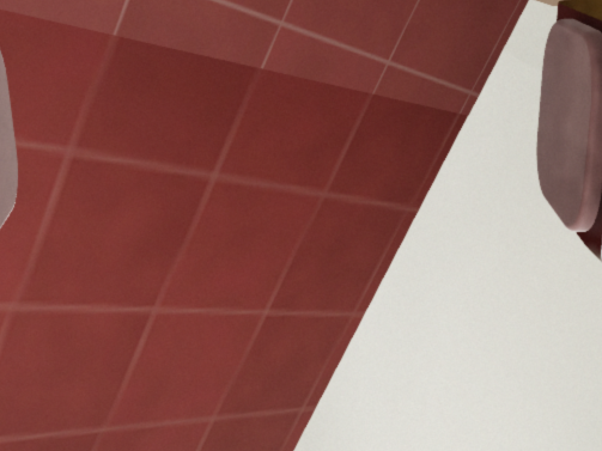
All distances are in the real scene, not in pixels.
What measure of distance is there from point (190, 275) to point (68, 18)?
768 millimetres

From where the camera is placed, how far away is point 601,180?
0.12 m

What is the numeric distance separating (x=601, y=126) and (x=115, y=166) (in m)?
1.68

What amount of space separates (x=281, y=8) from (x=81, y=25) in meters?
0.46

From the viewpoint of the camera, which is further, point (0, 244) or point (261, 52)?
point (261, 52)

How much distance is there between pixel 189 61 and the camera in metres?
1.71

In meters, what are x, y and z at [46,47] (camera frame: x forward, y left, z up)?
(1.498, 0.459, 0.321)

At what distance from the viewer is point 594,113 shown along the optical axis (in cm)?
11.7

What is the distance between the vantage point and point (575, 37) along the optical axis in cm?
12.4

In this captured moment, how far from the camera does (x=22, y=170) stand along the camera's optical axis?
1606 mm

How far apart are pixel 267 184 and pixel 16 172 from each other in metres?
1.91

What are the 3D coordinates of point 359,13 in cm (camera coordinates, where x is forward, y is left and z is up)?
(192.8, -13.4, 48.5)

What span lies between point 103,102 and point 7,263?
390 mm

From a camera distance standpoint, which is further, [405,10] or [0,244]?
[405,10]

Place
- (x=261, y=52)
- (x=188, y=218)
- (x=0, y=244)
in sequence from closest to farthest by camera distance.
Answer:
(x=0, y=244)
(x=261, y=52)
(x=188, y=218)

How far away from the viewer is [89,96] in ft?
5.28

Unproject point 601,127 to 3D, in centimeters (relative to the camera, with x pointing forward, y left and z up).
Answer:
(11.7, -4.1, 1.3)

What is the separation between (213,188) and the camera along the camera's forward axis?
1948mm

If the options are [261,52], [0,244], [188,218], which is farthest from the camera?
[188,218]

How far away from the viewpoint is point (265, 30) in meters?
1.78

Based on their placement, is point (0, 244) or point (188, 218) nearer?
point (0, 244)

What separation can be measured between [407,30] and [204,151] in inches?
23.55

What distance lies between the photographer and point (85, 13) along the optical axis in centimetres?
150.7
